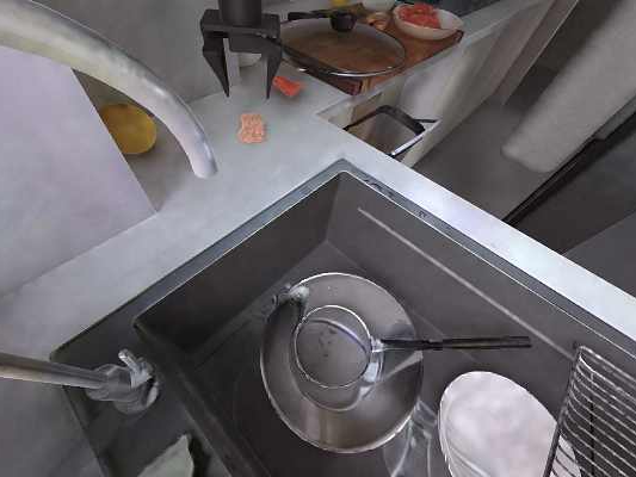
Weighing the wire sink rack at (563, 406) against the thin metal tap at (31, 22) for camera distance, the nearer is the thin metal tap.
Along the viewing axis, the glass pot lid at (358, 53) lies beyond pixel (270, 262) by 0.155 meters.
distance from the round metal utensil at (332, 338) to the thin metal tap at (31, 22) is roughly 0.475 meters
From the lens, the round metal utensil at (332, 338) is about 0.459 meters away.
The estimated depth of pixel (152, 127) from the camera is 0.374 meters.
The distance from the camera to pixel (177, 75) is 0.448 meters.
